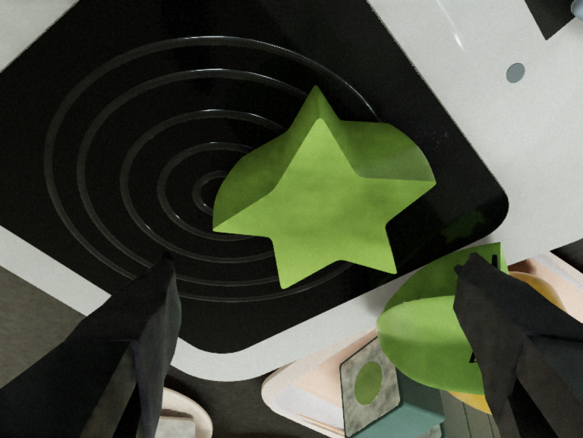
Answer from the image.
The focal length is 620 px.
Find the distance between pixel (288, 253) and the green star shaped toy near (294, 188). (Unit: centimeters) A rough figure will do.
~2 cm
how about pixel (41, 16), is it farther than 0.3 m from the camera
no
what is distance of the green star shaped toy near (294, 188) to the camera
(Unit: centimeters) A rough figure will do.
~12 cm
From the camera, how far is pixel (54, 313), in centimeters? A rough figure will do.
~25 cm
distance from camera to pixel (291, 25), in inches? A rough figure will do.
~5 in
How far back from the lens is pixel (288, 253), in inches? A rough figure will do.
~5 in
